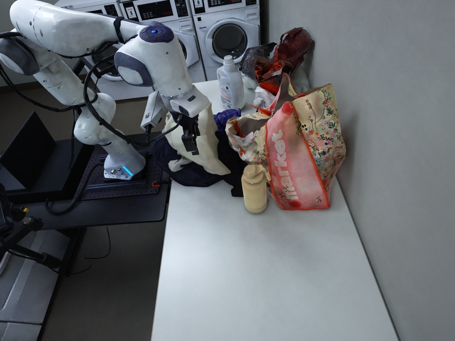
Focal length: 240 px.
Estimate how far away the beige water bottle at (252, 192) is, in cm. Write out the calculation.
Physical size ≈ 8.8 cm
Opposite edges: (243, 193), (266, 192)
Size in pixels = sqrt((266 - 243)^2 + (193 - 192)^2) = 23 px
Depth = focal length * physical size / size in pixels = 240 * 8.8 / 23 = 91.8 cm
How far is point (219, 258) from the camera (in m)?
0.90
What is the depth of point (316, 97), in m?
0.77
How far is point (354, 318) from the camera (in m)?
0.73
